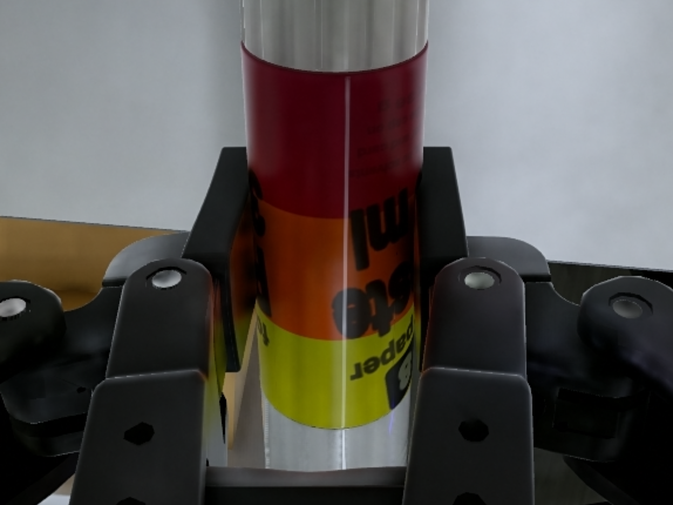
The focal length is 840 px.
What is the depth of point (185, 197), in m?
0.218
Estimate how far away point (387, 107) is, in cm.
12.4
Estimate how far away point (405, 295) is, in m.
0.144
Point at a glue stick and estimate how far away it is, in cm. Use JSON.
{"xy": [314, 177], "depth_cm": 12.6}
